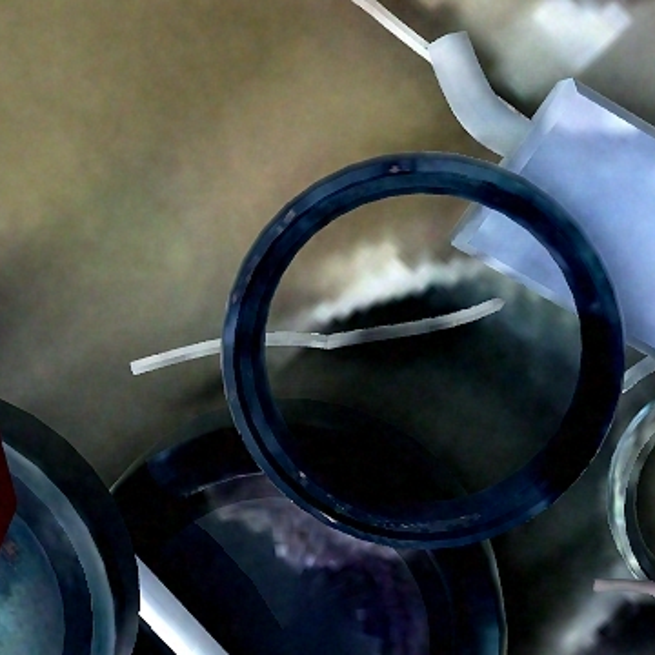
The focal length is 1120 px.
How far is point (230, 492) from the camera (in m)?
0.190
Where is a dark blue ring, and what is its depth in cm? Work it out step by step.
Position in the image: (375, 510)
Edges: (281, 209), (564, 493)
Span in the image = √((564 - 281)² + (493 - 209)²) = 401 px
Actual span ≈ 6.3 cm
Depth = focal length × actual span / span in the image = 1120 × 6.3 / 401 = 17.6 cm
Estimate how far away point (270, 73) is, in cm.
19.6
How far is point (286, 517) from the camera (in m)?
0.194
